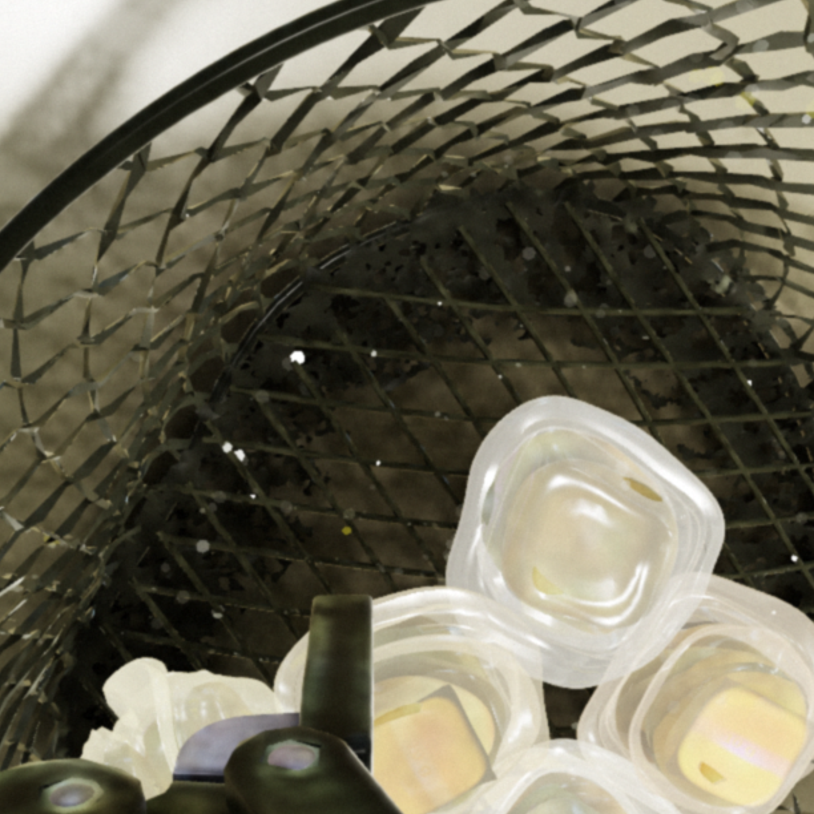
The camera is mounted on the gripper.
From the camera's perspective on the wrist, up or down to point at the spot at pixel [291, 68]?

up

remaining fingertip advance to the packaged snack at [573, 596] in cm? No need to be exact.

3

Is the spot at pixel [291, 68] positioned to the left or right of the gripper in this frame?

left

how far forward must the claw go to be level with the spot at pixel [291, 68]
Measure in cm. No need to be exact.

7

